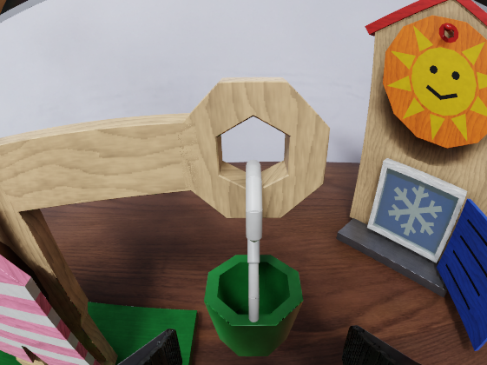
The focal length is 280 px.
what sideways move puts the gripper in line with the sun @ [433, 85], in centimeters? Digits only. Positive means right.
14.8
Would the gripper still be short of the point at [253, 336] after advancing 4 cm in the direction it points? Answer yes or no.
No.
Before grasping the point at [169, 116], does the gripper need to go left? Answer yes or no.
Yes.
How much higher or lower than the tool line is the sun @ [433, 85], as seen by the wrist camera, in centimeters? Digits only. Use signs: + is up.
11.7
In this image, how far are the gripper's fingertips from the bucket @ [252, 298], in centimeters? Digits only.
1.8
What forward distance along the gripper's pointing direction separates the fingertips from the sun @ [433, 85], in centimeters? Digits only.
14.0
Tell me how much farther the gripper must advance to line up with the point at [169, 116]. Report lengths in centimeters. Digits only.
1.6
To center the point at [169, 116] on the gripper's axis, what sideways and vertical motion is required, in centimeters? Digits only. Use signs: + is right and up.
(-3.0, 7.4)
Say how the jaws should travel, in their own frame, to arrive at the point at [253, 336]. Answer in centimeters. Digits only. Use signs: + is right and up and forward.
(-0.3, -1.1, 1.6)
